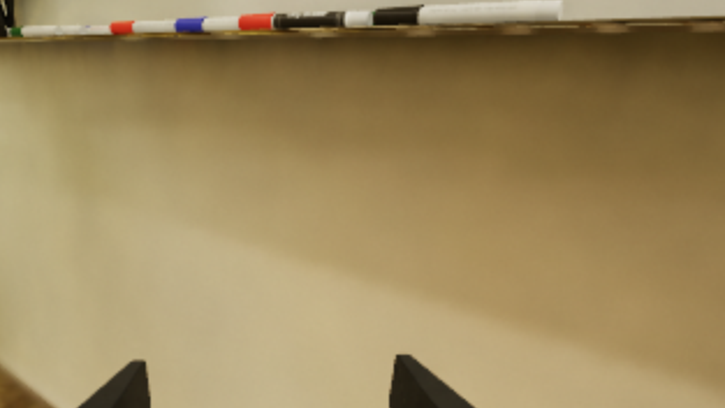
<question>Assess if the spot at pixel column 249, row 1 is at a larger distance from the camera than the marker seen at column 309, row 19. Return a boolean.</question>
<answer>true</answer>
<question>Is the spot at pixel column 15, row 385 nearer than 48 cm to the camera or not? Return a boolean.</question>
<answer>false</answer>
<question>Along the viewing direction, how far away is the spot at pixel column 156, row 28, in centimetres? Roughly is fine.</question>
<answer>Close to 58 cm.</answer>
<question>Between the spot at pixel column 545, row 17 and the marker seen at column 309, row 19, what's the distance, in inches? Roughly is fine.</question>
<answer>Looks like 8 in.</answer>
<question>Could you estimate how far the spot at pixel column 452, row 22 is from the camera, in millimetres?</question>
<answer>410 mm, roughly.</answer>
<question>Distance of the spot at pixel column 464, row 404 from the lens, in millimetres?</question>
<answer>88 mm, roughly.</answer>
